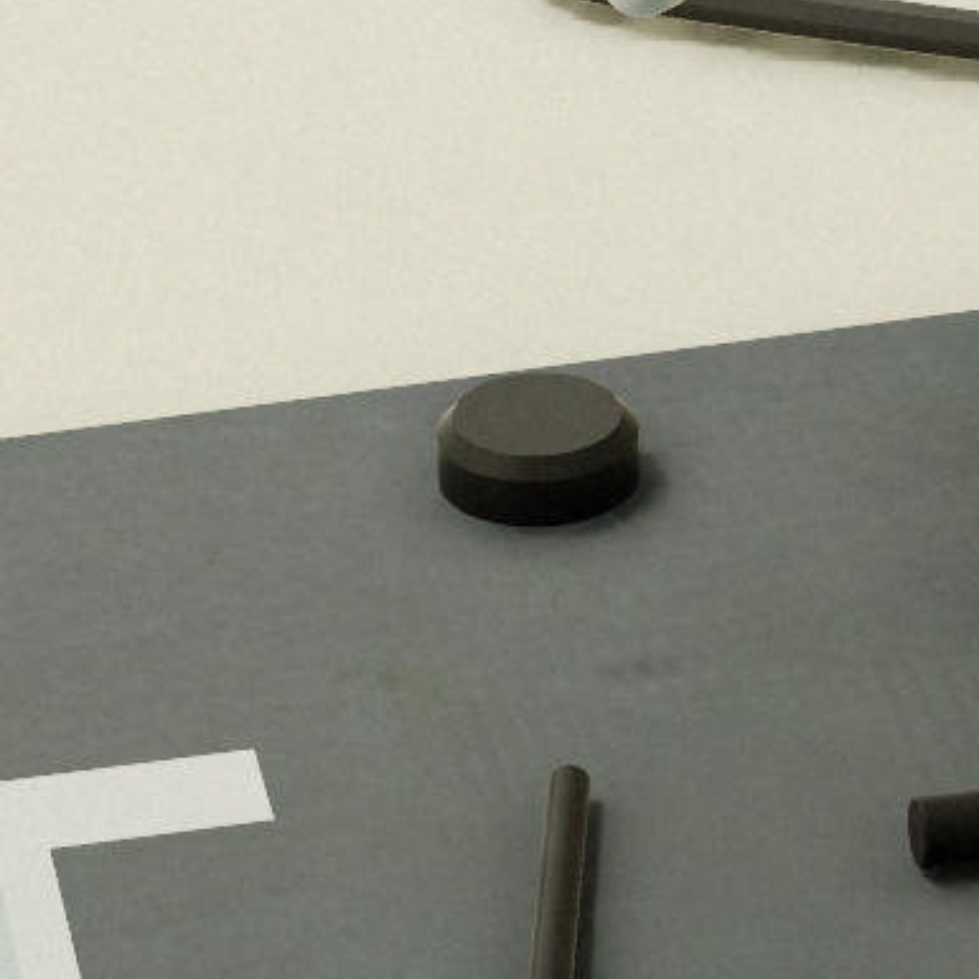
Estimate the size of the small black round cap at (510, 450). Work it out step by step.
Actual size ≈ 1.5 cm
Endpoints: (437, 450), (640, 450)
Apparent size = 640 - 437 = 203 px
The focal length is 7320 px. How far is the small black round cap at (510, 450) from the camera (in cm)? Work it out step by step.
Depth = focal length × actual size / apparent size = 7320 × 1.5 / 203 = 54.1 cm
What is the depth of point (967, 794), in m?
0.515
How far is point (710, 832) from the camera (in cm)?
52.0
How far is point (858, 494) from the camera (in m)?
0.562
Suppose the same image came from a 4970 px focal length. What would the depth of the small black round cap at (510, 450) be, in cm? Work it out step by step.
Depth = focal length × actual size / apparent size = 4970 × 1.5 / 203 = 36.7 cm
